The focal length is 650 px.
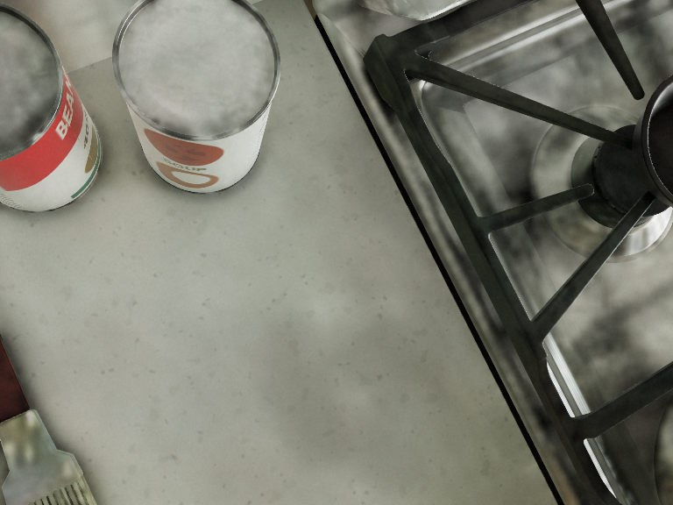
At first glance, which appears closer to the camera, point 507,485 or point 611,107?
point 507,485

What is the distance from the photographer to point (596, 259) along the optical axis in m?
0.391

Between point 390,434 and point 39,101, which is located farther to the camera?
point 390,434

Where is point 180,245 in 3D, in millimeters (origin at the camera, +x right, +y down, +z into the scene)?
(-93, -4, 389)

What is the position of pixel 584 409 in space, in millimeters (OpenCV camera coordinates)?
(172, 109, 453)

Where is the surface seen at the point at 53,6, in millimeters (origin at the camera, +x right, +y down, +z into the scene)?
(-139, -121, 320)

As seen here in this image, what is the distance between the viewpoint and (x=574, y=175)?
0.462 metres

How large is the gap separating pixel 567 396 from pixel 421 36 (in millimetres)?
247

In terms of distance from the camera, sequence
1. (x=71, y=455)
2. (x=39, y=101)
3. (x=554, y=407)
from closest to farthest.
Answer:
(x=39, y=101) < (x=71, y=455) < (x=554, y=407)

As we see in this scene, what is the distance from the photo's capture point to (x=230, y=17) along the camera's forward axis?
300 millimetres

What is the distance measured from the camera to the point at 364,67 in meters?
0.419

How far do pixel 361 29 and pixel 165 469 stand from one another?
29.5 cm

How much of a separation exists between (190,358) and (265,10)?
0.224 meters

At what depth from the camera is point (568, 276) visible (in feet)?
1.532

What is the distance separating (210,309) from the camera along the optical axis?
38.8 centimetres

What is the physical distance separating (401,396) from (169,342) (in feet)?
0.473

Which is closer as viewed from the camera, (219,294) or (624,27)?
(219,294)

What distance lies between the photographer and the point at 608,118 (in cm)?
48.4

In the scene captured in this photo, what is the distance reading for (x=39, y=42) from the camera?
28.5 cm

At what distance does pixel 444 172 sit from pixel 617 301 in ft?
0.612

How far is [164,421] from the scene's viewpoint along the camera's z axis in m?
0.375

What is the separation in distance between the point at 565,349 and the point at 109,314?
305 millimetres

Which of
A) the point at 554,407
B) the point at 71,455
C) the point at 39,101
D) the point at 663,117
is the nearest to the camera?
the point at 39,101
